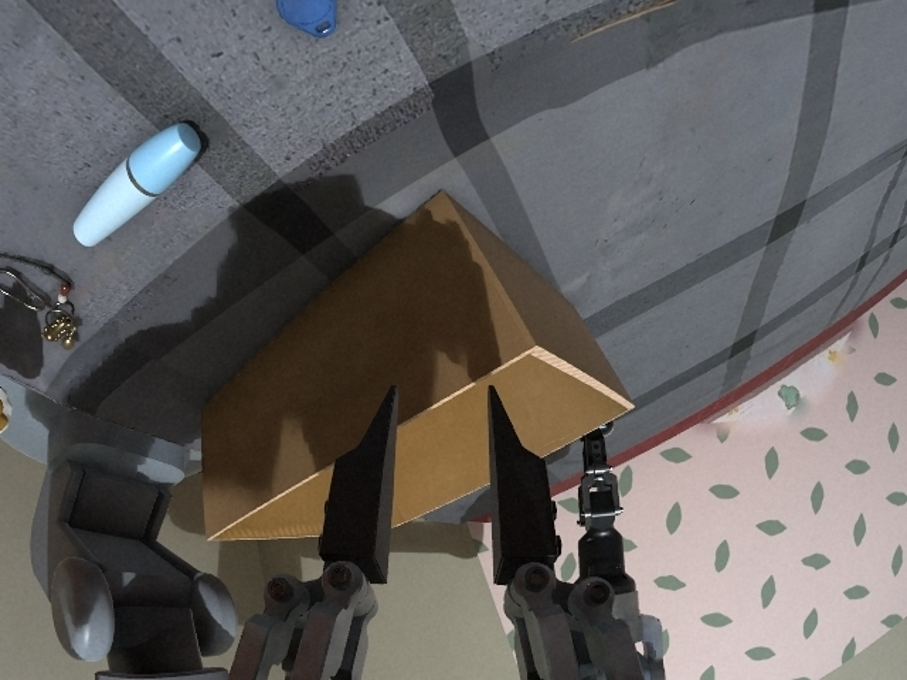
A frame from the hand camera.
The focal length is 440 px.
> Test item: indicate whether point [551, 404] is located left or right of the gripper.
Going by the photo, right.
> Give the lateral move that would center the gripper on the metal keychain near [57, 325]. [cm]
From here, 26.5 cm to the left.
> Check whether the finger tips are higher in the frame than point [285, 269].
No.
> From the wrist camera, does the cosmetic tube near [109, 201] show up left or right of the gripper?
Going by the photo, left.
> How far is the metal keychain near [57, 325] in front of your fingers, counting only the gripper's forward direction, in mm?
75 mm forward.
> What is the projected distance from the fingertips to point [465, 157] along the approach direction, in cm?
16.6 cm.
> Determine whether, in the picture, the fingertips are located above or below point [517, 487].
The fingertips appear above point [517, 487] in the picture.
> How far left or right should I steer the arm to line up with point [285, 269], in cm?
10.5 cm to the left to line up with point [285, 269].
